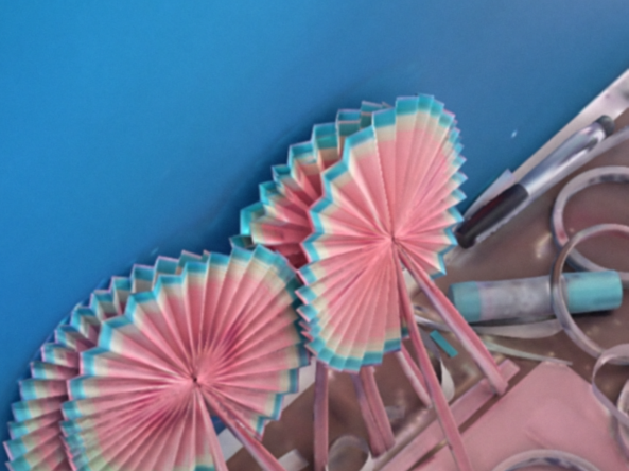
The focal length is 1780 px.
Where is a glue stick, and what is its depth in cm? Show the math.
Position in the image: (535, 292)
Edge pixels: (498, 281), (502, 318)
Apparent size = √((502 - 498)² + (318 - 281)²) = 37 px
Real size ≈ 2.4 cm
Distance from the camera = focal length · real size / apparent size = 1780 · 2.4 / 37 = 115.5 cm
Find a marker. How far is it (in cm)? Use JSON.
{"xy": [570, 146], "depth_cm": 119.3}
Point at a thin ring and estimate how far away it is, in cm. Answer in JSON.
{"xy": [564, 316], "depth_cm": 111.5}
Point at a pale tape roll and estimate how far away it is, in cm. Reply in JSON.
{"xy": [511, 465], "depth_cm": 107.9}
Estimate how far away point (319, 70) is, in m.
0.86
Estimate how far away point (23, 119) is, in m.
0.68
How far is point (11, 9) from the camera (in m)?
0.63
